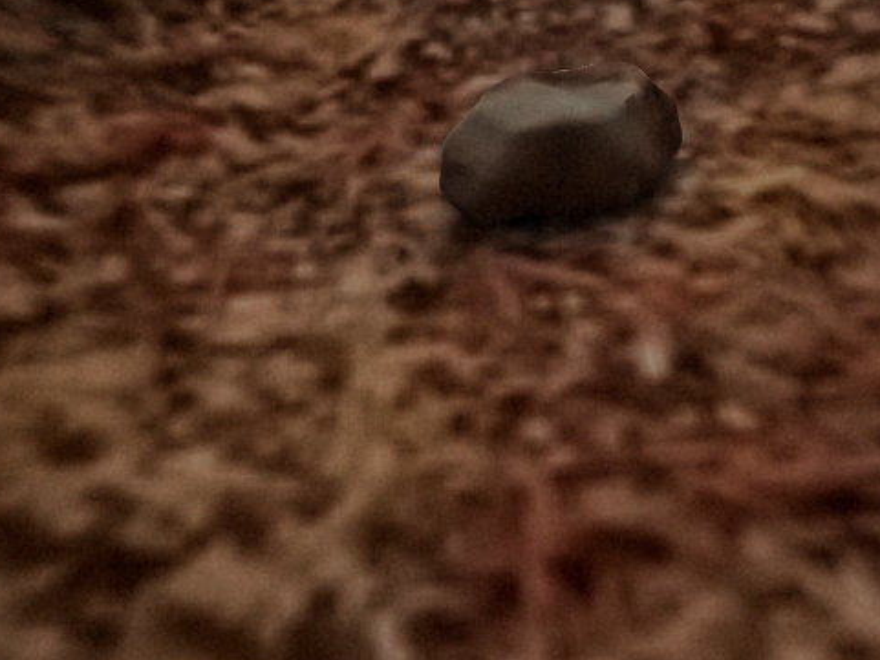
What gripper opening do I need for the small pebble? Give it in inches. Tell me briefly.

About 1.0 inches.

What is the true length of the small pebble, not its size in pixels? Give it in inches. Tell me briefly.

1.7 inches end to end.

